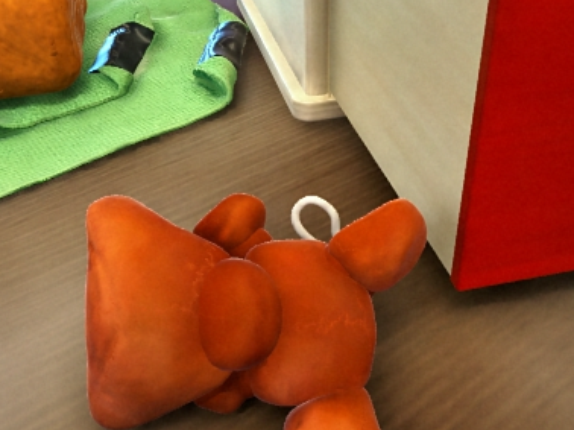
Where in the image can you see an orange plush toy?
(271,318)

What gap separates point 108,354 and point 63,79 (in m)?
0.16

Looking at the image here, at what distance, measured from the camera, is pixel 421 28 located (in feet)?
0.54

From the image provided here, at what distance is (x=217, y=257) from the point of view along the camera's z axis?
5.63 inches

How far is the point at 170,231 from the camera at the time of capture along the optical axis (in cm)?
14.3

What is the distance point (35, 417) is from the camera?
15.3cm

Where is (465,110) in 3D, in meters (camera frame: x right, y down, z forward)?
(0.039, -0.023, 0.148)

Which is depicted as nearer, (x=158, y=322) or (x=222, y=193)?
(x=158, y=322)

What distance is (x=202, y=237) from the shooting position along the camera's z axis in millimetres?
151

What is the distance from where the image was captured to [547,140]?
0.483 feet

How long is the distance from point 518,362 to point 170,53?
217 millimetres

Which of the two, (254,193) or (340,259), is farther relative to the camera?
(254,193)

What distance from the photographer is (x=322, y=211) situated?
0.21m

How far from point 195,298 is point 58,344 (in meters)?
0.06

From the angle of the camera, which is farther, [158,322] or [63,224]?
[63,224]

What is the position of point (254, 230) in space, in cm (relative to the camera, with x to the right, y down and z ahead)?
(-0.7, 0.3, 15.2)

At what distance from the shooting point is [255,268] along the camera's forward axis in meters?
0.14

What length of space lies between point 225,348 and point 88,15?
271 mm
